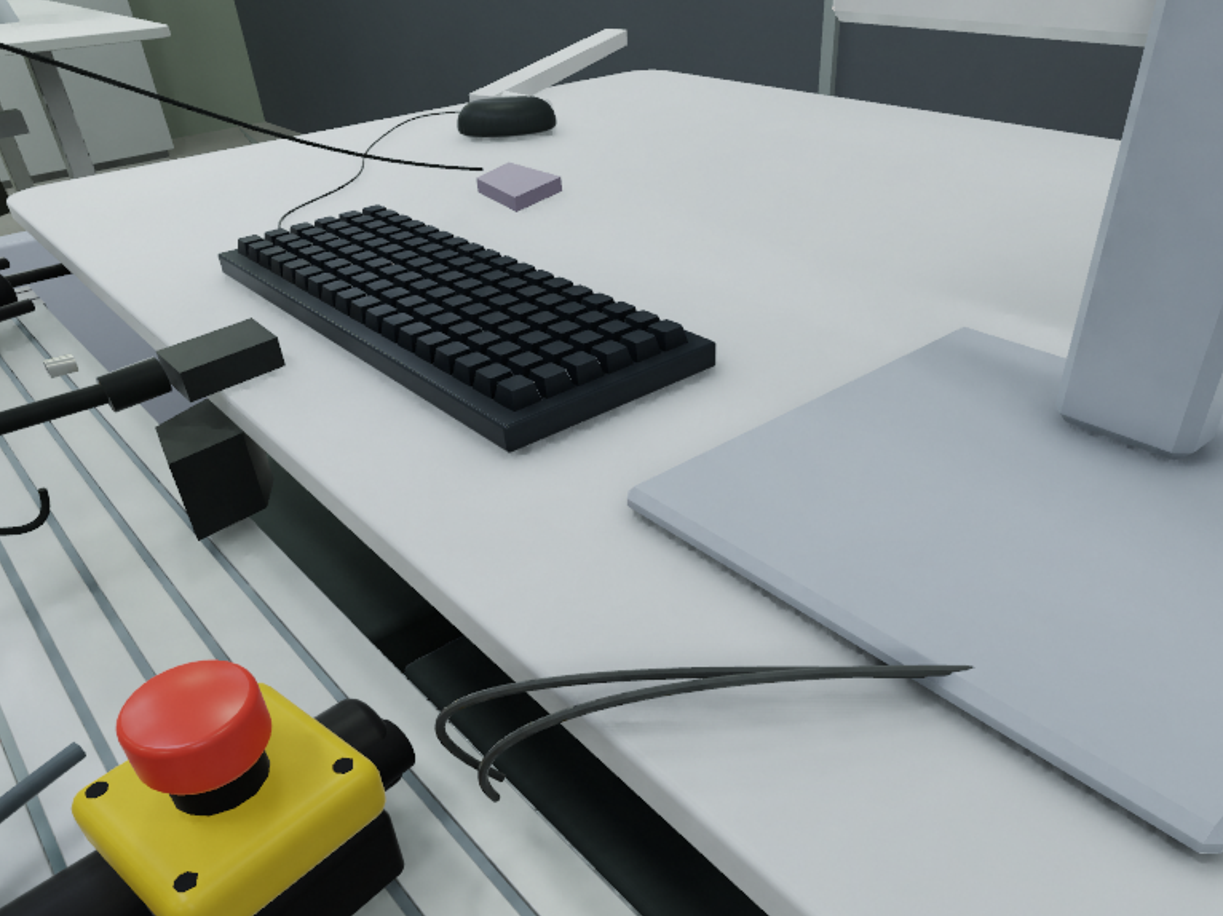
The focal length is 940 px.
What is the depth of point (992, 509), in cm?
36.2
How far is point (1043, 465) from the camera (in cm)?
38.7
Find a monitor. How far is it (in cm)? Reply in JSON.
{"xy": [1163, 575], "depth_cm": 32.5}
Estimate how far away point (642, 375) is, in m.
0.470
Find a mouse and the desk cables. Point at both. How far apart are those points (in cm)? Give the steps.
Mouse: pixel (484, 114), depth ≈ 94.9 cm
Desk cables: pixel (460, 754), depth ≈ 33.3 cm
Offset across the image ≈ 53.8 cm
Depth offset = 94.9 − 33.3 = 61.6 cm
Total distance = √(offset across the image² + depth offset²) = √(53.8² + 61.6²) = 81.8 cm
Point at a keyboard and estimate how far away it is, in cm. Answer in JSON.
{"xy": [396, 273], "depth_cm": 57.7}
